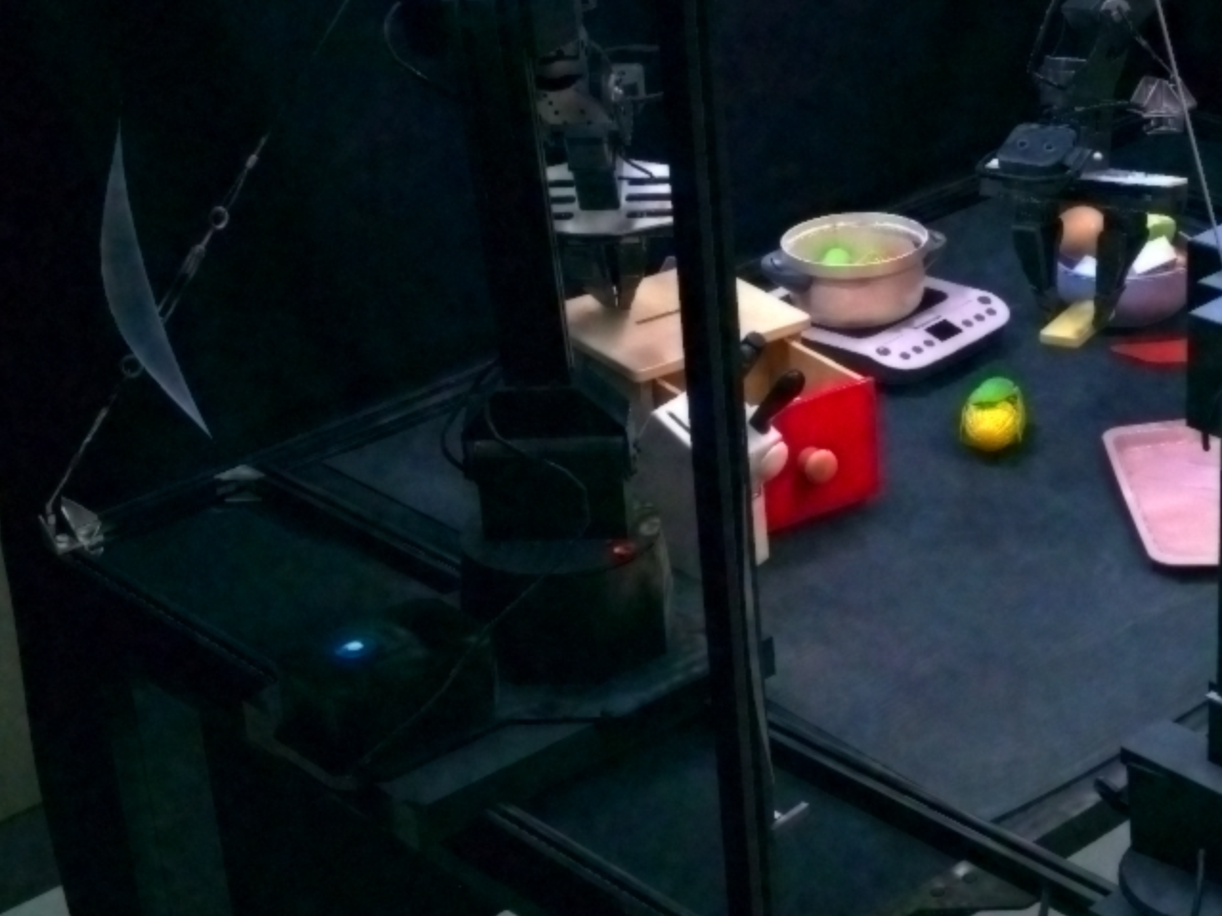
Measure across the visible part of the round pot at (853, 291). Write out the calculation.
Physical size ≈ 12.9 cm
Edges: (761, 270), (925, 270)
Size in the image = 925 − 761 = 164 px
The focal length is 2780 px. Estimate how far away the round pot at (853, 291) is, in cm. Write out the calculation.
Depth = focal length × physical size / size in the image = 2780 × 12.9 / 164 = 218.7 cm
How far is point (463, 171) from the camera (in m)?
2.14
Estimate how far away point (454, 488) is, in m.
2.04
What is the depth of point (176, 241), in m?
1.98
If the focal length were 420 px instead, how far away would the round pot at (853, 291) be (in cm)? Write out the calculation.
Depth = focal length × physical size / size in the image = 420 × 12.9 / 164 = 33.0 cm
